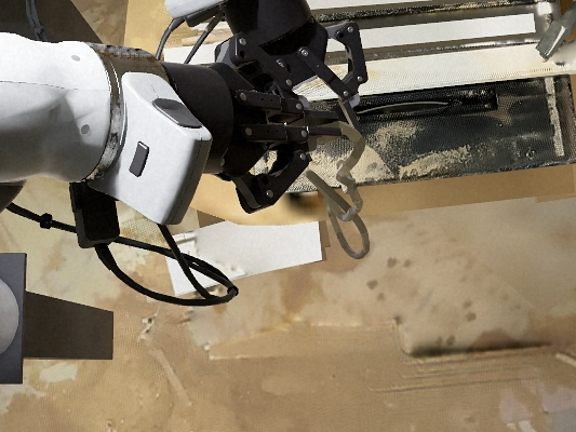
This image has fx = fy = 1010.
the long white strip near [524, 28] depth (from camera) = 1.54 m.
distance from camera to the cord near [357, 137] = 0.81 m.
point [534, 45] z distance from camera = 1.55 m.
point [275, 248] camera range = 2.07 m.
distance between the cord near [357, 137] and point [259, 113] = 0.12 m.
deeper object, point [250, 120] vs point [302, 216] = Point [302, 216].
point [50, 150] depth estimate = 0.59 m.
